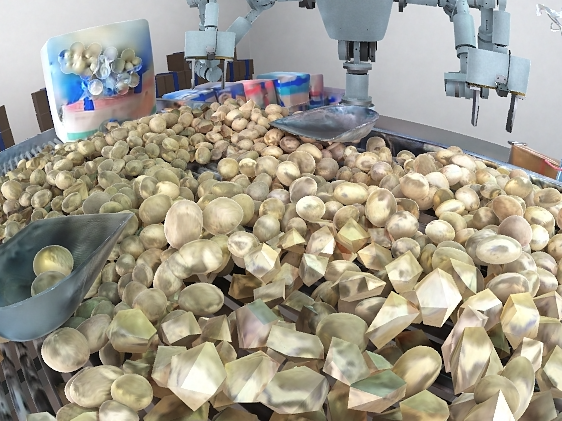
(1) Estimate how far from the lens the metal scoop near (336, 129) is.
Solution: Approx. 76.9 cm
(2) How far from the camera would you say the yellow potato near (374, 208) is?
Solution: Approx. 38.9 cm
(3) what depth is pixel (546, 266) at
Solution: Approx. 26.3 cm
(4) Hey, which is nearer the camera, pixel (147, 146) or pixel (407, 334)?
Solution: Pixel (407, 334)
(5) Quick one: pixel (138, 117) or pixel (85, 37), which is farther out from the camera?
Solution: Pixel (138, 117)
